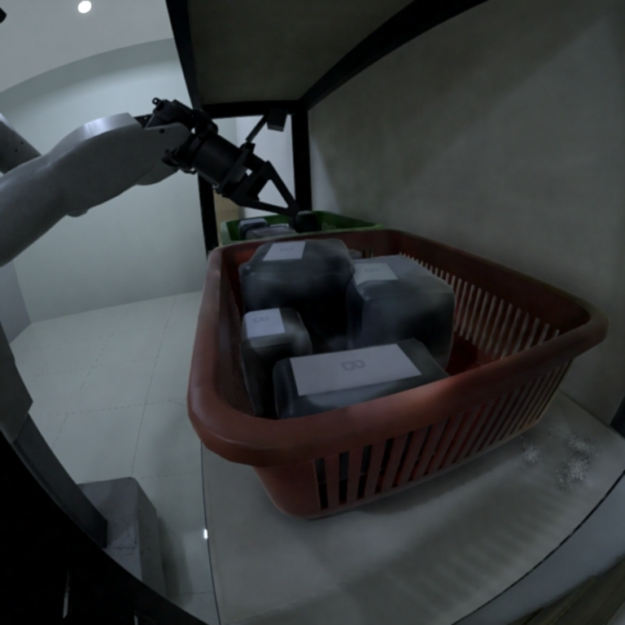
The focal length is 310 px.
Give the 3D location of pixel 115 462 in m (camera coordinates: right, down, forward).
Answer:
(-1.006, 0.769, 1.247)

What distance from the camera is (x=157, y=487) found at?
114.8 cm

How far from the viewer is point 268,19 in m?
0.289

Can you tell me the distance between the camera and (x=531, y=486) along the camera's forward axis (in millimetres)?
140

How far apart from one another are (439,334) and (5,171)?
40.57 inches

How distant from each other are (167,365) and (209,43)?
2155 millimetres

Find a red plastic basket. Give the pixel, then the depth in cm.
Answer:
(225, 408), 10.0 cm

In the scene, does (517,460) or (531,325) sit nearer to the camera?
(517,460)

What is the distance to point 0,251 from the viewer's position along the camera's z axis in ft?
0.758

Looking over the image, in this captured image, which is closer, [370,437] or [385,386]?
[370,437]

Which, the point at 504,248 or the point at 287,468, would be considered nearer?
the point at 287,468

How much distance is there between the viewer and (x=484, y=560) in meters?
0.106

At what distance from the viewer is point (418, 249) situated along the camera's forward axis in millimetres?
358

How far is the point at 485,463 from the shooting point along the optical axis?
0.545 ft

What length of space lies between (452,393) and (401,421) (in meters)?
0.022

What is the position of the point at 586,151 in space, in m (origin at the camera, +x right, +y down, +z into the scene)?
(0.212, -0.124, 0.152)

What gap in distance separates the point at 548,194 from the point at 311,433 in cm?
27.0

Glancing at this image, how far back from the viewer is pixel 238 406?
0.480ft
